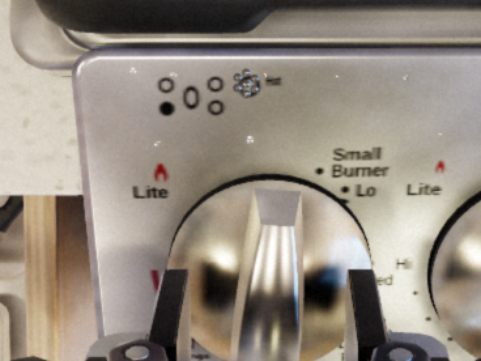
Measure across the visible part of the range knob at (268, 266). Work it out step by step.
Actual size ≈ 5.2 cm
Edge pixels: (221, 184), (320, 356)
Size in the image = √((320 - 221)² + (356 - 184)²) = 198 px
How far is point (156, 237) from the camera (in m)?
0.234
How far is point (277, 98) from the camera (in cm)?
21.8
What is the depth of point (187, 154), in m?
0.225
